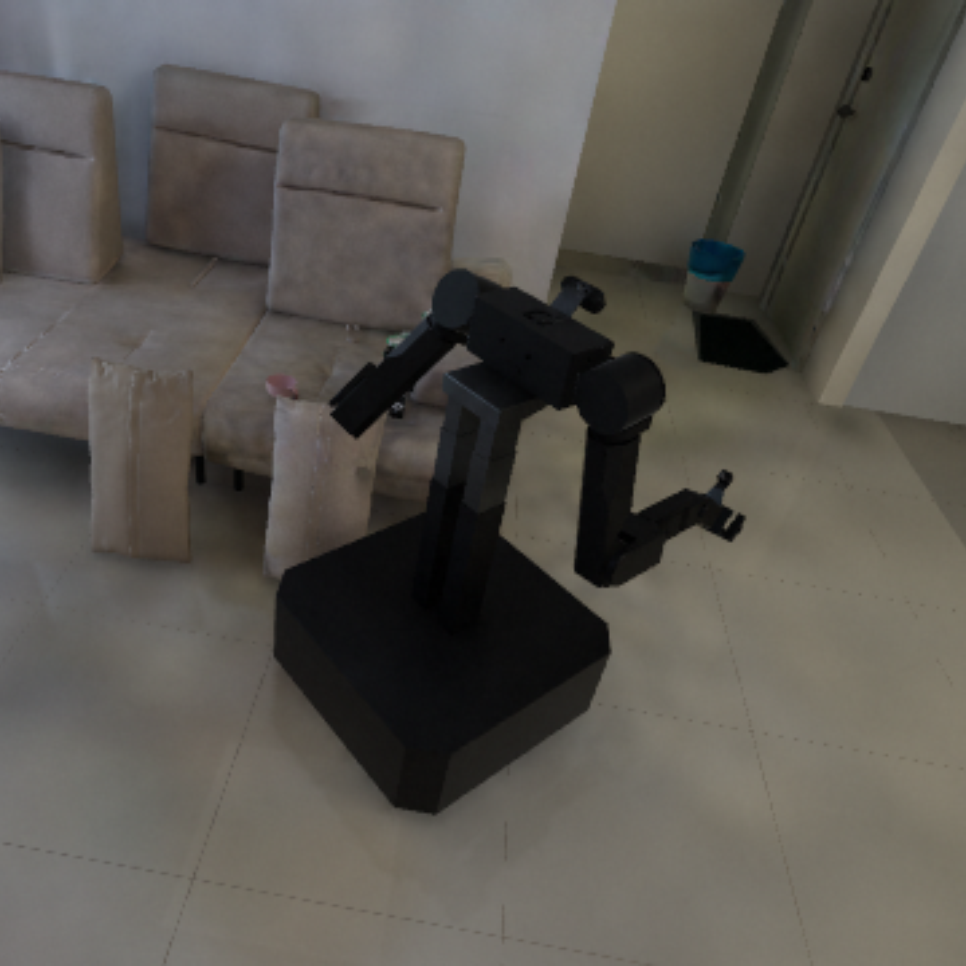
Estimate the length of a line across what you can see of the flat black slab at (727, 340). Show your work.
True size ≈ 39.0 cm
Endpoints: (695, 335), (777, 349)
Size in pixels = √((777 - 695)² + (349 - 335)²) = 83 px
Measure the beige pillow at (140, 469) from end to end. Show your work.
True size ≈ 50.7 cm
Endpoints: (140, 368), (140, 557)
Size in pixels = 557 - 368 = 189 px
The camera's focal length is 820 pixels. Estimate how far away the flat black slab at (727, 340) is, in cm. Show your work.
Depth = focal length × true size / size in pixels = 820 × 39.0 / 83 = 385.3 cm
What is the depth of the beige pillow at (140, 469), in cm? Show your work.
Depth = focal length × true size / size in pixels = 820 × 50.7 / 189 = 220.0 cm
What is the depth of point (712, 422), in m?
3.208
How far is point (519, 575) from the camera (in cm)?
200.6
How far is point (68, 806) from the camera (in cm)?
165.4
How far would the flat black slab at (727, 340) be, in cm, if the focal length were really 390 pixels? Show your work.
Depth = focal length × true size / size in pixels = 390 × 39.0 / 83 = 183.3 cm
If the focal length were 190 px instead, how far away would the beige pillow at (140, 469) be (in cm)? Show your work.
Depth = focal length × true size / size in pixels = 190 × 50.7 / 189 = 51.0 cm
